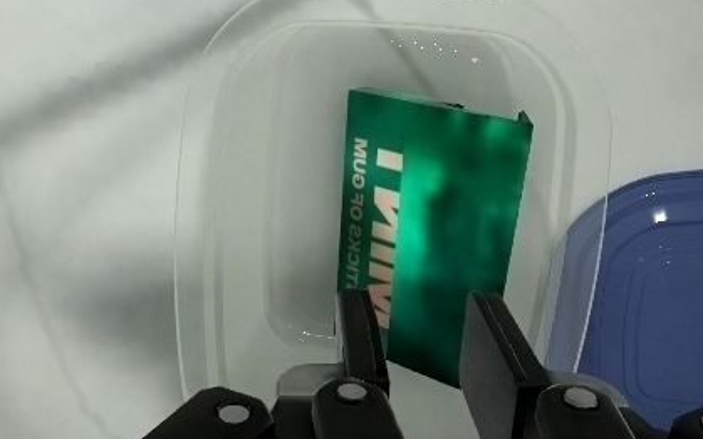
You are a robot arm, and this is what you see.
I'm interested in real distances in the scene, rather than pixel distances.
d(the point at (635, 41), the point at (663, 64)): 1.2 centimeters.
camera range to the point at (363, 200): 27.6 centimeters.
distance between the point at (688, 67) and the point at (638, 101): 1.7 centimeters.
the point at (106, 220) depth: 30.3 centimeters.
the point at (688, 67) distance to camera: 27.0 centimeters.
